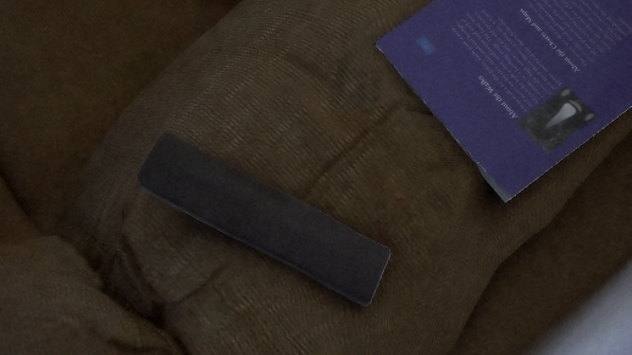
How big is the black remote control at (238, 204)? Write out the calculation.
Physical size ≈ 17.8 cm
Endpoints: (147, 157), (380, 278)
Size in the image = √((380 - 147)² + (278 - 157)²) = 263 px
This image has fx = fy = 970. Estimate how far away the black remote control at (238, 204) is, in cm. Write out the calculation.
Distance from the camera = focal length × physical size / size in the image = 970 × 17.8 / 263 = 65.7 cm
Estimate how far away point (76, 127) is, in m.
1.07
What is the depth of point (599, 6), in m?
0.72
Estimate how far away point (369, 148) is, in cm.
69.6
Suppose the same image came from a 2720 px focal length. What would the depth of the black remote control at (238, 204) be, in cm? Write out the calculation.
Distance from the camera = focal length × physical size / size in the image = 2720 × 17.8 / 263 = 184.1 cm
